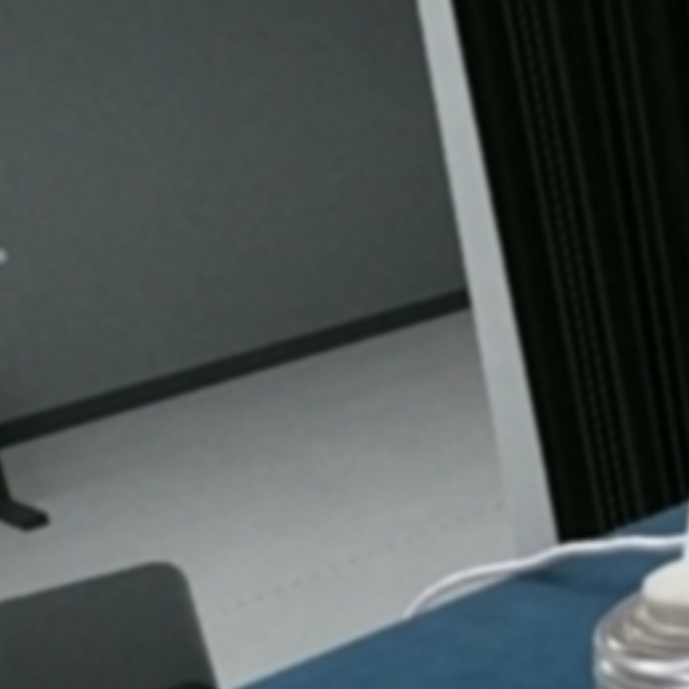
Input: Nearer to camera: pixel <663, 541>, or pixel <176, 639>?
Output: pixel <663, 541>
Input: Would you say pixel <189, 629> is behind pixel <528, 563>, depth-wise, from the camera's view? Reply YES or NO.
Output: YES
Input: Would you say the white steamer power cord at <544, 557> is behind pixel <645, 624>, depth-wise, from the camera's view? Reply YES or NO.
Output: YES
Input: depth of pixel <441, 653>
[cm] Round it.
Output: 59
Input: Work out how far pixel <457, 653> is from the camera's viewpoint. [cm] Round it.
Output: 58
